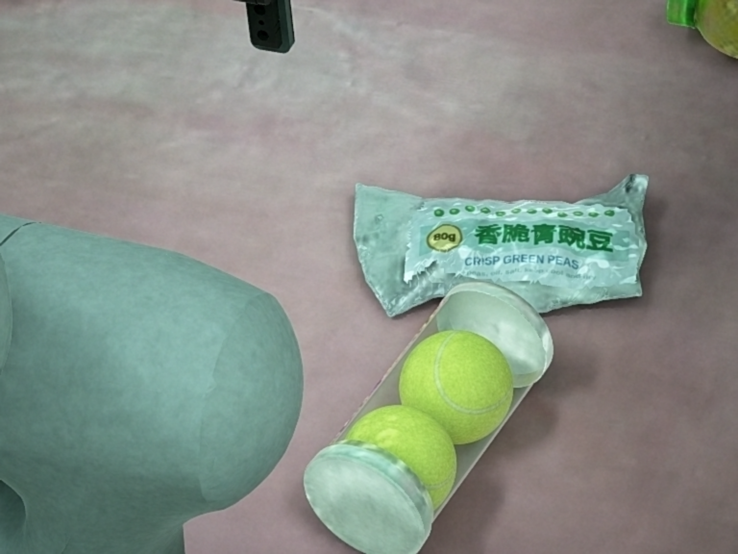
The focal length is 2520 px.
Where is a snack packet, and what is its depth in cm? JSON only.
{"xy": [578, 240], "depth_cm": 155.2}
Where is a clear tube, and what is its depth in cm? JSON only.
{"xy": [446, 364], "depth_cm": 142.9}
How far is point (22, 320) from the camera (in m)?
1.028
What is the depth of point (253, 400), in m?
1.022
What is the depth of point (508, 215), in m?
1.575
